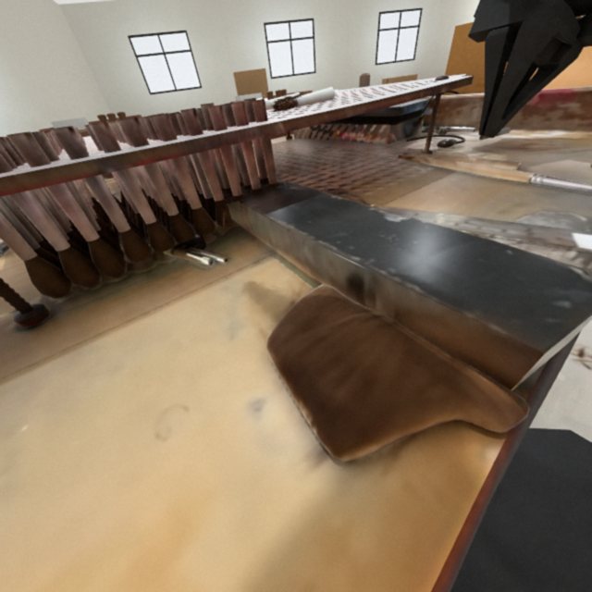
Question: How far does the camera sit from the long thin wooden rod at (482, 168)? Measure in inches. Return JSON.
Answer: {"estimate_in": 7.7}

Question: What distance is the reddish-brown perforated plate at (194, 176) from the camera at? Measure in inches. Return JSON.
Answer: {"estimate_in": 6.3}

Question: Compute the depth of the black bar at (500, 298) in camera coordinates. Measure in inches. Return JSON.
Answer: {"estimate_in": 2.7}

